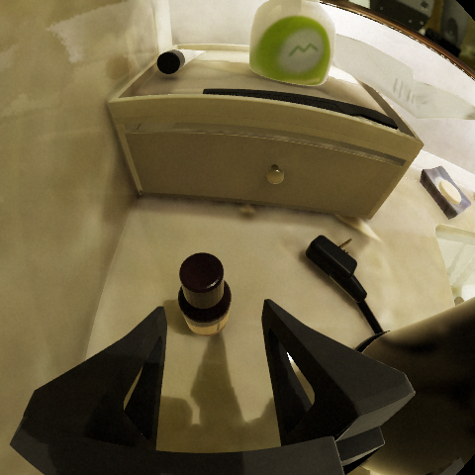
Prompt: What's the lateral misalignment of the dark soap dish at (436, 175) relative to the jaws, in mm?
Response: right 372 mm

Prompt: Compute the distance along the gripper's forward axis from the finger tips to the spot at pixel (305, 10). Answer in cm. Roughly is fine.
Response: 10 cm

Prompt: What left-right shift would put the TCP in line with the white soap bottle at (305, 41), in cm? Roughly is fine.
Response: right 8 cm

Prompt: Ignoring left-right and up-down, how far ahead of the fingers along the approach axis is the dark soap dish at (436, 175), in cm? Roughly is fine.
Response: 18 cm

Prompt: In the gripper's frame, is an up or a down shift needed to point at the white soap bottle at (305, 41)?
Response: up

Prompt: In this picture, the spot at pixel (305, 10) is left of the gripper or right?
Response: right

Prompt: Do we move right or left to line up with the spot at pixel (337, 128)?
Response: right

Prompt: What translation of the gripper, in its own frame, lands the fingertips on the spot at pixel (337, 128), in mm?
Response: right 92 mm; up 93 mm; forward 75 mm

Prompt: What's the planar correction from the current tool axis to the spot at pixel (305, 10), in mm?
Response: right 78 mm; up 202 mm

